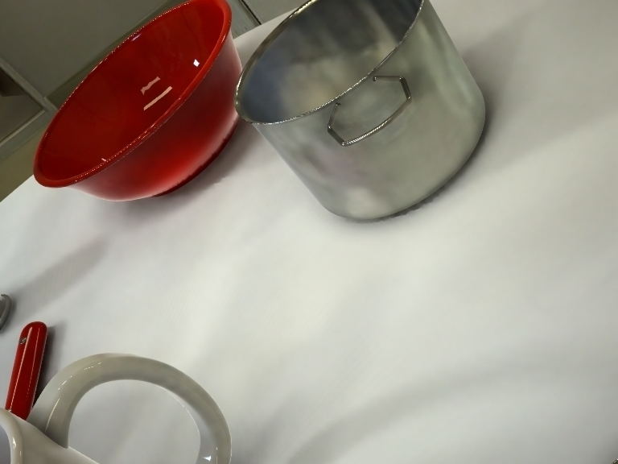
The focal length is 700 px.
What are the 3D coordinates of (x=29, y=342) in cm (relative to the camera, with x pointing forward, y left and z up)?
(40.0, 15.9, -6.3)

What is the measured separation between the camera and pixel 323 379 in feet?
0.889

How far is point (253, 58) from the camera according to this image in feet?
1.076

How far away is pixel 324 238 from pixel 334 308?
44 millimetres

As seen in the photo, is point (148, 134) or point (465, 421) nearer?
point (465, 421)

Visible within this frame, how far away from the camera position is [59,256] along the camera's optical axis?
477mm

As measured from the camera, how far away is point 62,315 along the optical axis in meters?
0.423

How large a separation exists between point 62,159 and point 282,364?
0.258m

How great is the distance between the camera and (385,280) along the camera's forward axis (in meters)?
0.285

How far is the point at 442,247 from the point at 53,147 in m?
0.303

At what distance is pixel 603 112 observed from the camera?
0.902ft

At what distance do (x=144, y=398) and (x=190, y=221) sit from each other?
0.380ft

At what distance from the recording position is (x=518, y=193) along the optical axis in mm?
274

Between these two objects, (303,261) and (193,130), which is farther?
(193,130)

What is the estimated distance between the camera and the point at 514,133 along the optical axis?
29.7 centimetres

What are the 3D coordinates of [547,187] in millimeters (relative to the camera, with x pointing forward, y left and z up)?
(267, -91, 17)

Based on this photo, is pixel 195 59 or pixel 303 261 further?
pixel 195 59
